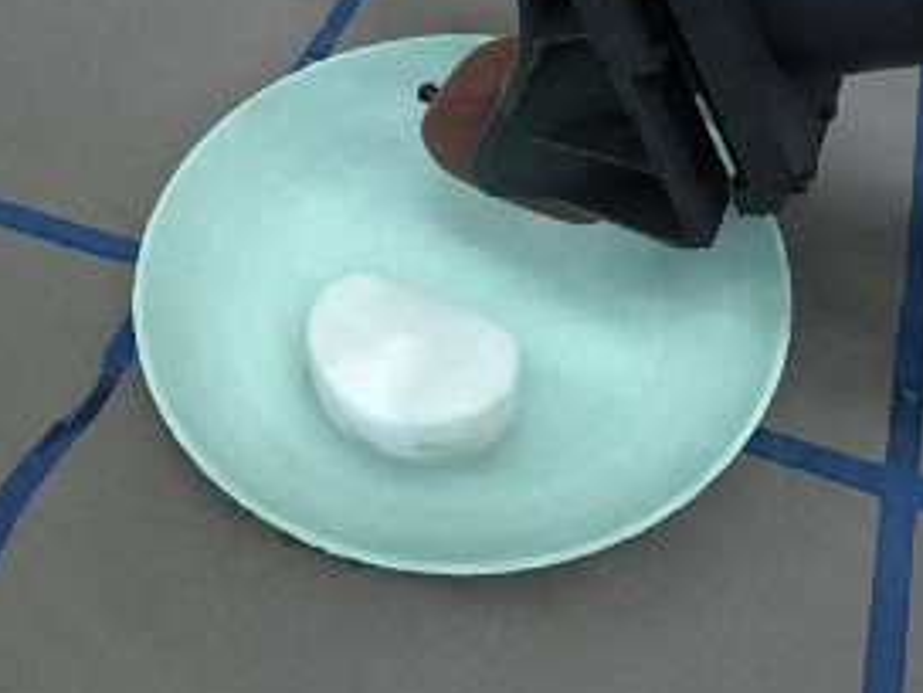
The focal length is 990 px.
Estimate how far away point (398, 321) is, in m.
0.27
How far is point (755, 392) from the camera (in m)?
0.28
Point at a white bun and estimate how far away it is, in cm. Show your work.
Position in the image: (398, 354)
Edges: (305, 339), (511, 414)
Span in the image = √((511 − 305)² + (414 − 339)²) = 219 px
Real span ≈ 6.1 cm
Depth = focal length × real span / span in the image = 990 × 6.1 / 219 = 27.6 cm
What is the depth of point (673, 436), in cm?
28.3
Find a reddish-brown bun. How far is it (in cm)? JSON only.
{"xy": [476, 90], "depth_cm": 26.9}
